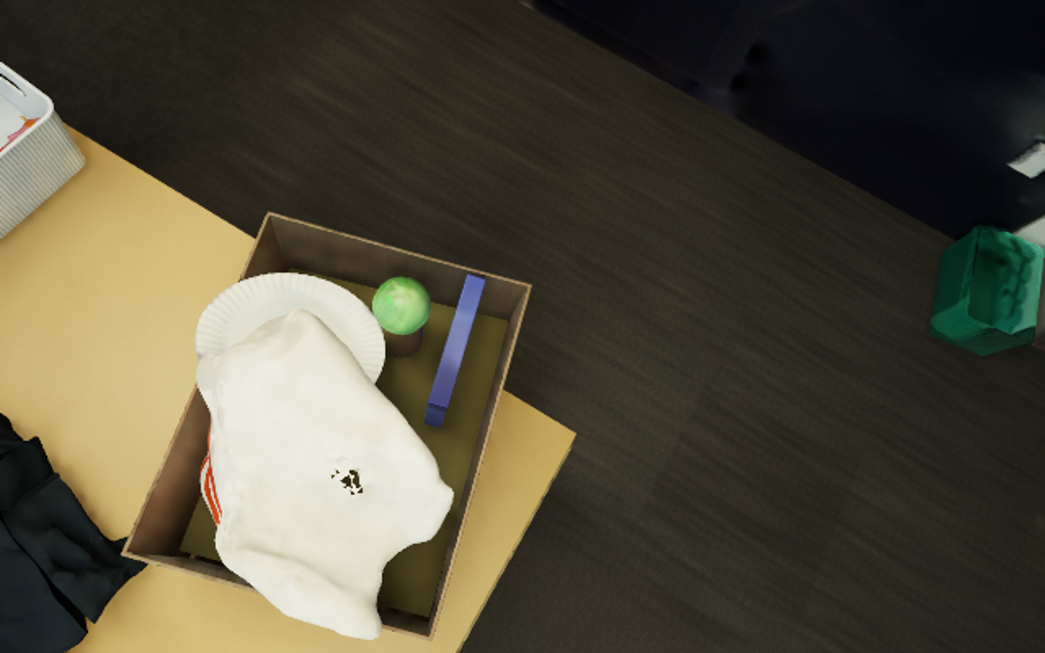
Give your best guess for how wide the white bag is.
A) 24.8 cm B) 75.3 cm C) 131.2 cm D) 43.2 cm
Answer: A) 24.8 cm
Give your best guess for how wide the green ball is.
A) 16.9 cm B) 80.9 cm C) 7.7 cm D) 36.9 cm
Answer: C) 7.7 cm
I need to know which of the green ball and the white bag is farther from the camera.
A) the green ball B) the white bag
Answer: A) the green ball
